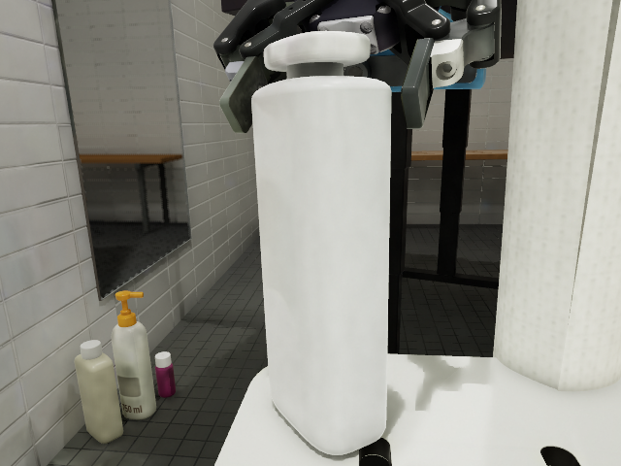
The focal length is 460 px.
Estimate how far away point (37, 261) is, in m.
0.895
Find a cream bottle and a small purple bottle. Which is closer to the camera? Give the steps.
Cream bottle: pixel (107, 411), depth ≈ 97.5 cm
Small purple bottle: pixel (168, 384), depth ≈ 114.3 cm
Depths: 97.5 < 114.3
Closer: cream bottle
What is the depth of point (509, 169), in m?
0.286
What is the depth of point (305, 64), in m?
0.200
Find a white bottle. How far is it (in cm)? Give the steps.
Pixel: (137, 344)
Edge pixels: (124, 290), (139, 419)
Apparent size = √((139 − 124)² + (419 − 290)²) = 130 px
Real size ≈ 30.5 cm
Distance from the camera = focal length × real size ÷ apparent size = 460 × 30.5 ÷ 130 = 107.9 cm
